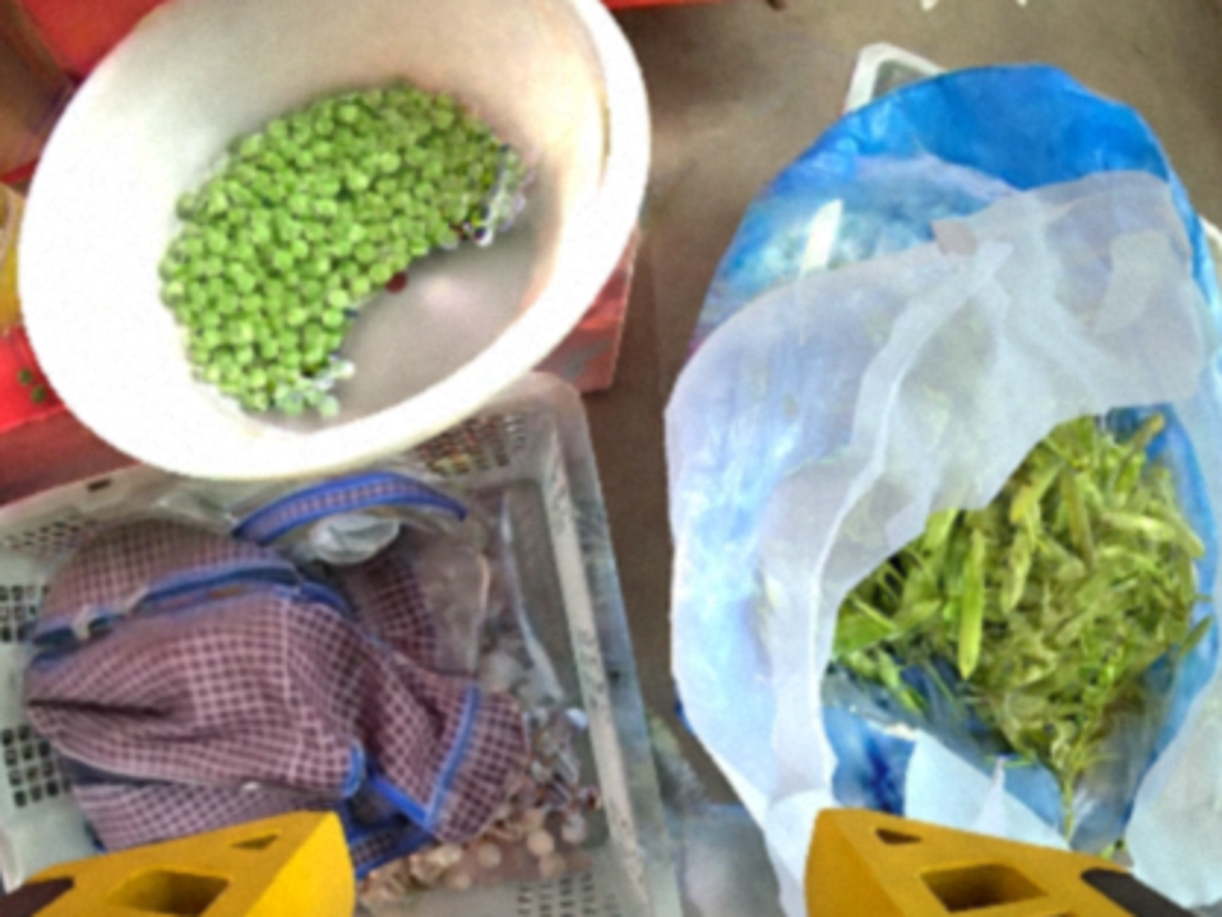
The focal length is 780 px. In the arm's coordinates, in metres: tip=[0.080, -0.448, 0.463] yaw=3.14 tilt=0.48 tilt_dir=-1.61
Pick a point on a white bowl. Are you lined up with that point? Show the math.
White bowl: at (528, 83)
Where the gripper would land: (574, 638)
Offset right in the picture ~ -0.019 m
Offset up in the picture ~ 0.269 m
Picture right, in the arm's axes = (cos(yaw), sin(yaw)) = (cos(3.14), sin(3.14)) = (-1.000, 0.002)
Picture up, in the arm's axes = (-sin(yaw), cos(yaw)) = (-0.002, -1.000)
Move = offset right * picture right + offset up * picture up = -0.019 * (-1.000, 0.002) + 0.269 * (-0.002, -1.000) = (0.018, -0.269) m
New position = tip + move = (0.080, -0.448) + (0.018, -0.269) = (0.098, -0.717) m
Length of the move = sqrt(0.018**2 + (-0.269)**2) = 0.270 m
Lined up (within 0.02 m)? 0.270 >= 0.02, so no
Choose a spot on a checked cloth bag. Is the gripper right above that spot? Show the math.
Checked cloth bag: at (265, 663)
Where the gripper would land: (574, 638)
Offset right in the picture ~ -0.159 m
Offset up in the picture ~ -0.004 m
Picture right, in the arm's axes = (cos(yaw), sin(yaw)) = (cos(3.14), sin(3.14)) = (-1.000, 0.002)
Picture up, in the arm's axes = (-sin(yaw), cos(yaw)) = (-0.002, -1.000)
Move = offset right * picture right + offset up * picture up = -0.159 * (-1.000, 0.002) + (-0.004) * (-0.002, -1.000) = (0.159, 0.004) m
New position = tip + move = (0.080, -0.448) + (0.159, 0.004) = (0.239, -0.444) m
Length of the move = sqrt(0.159**2 + 0.004**2) = 0.159 m
Lined up (within 0.02 m)? 0.159 >= 0.02, so no
